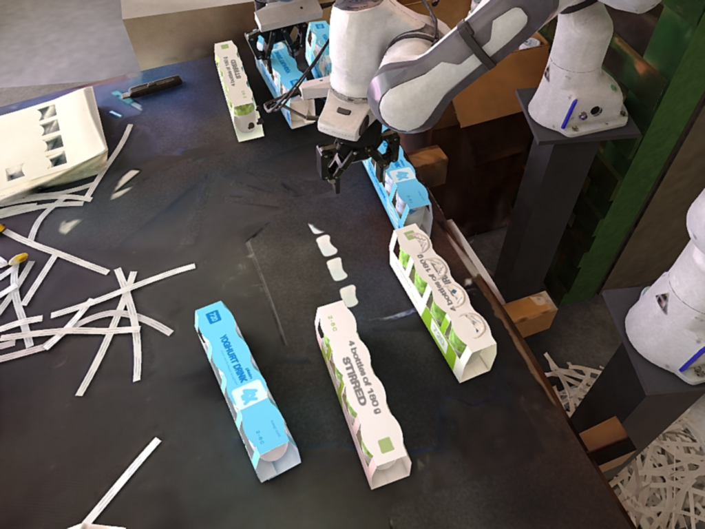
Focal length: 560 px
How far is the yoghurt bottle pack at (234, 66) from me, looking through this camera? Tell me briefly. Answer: The depth is 52.2 inches.
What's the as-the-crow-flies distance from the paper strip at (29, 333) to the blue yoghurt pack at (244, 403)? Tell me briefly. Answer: Just about 18.7 inches.
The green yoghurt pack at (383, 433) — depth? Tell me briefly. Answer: I'd estimate 30.4 inches.
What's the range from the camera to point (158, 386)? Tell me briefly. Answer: Roughly 36.7 inches from the viewpoint.
